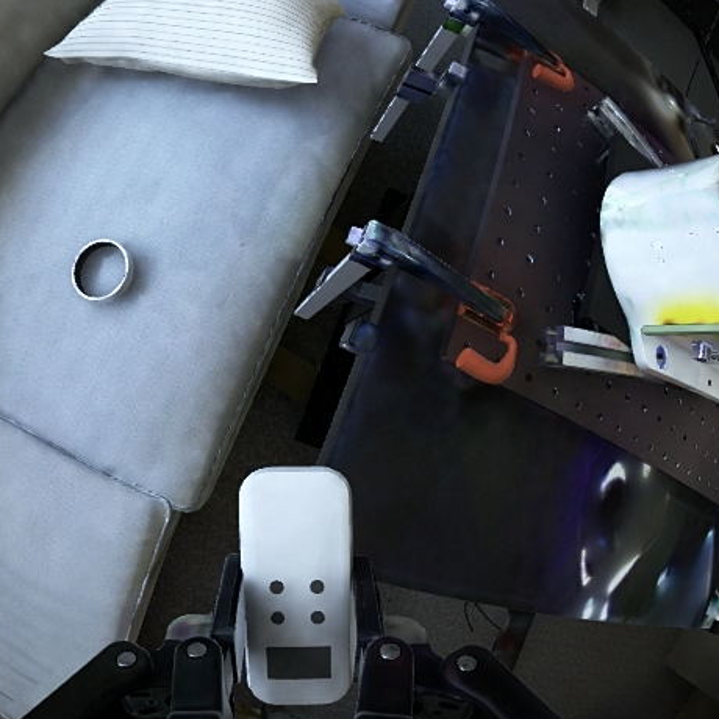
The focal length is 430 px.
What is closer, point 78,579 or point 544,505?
point 544,505

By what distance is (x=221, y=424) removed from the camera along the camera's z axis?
56.5 cm

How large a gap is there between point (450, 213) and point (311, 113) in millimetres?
441

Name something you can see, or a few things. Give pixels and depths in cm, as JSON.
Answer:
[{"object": "sofa seat cushion", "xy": [39, 558], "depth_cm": 46.5}, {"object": "small white pillow", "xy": [280, 35], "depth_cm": 45.9}, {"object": "white remote control", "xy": [274, 563], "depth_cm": 11.3}]

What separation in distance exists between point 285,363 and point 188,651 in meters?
0.875

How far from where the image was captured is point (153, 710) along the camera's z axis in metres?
0.071

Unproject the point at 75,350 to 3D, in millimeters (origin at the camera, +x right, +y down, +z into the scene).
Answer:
(-388, -22, 505)

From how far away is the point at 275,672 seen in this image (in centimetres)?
10.4

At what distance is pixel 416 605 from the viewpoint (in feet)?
3.434

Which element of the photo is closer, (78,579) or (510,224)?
(510,224)

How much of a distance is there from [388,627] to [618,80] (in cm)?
51.6

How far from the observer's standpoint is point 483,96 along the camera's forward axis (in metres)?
0.290

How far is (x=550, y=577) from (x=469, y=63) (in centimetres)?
41.4

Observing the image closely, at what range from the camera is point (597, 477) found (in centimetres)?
30.3

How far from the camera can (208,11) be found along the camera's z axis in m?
0.440

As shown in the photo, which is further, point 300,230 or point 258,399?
point 258,399

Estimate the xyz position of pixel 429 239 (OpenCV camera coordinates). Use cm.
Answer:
(4.6, -7.8, 27.1)

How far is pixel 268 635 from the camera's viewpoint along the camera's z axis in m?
0.107
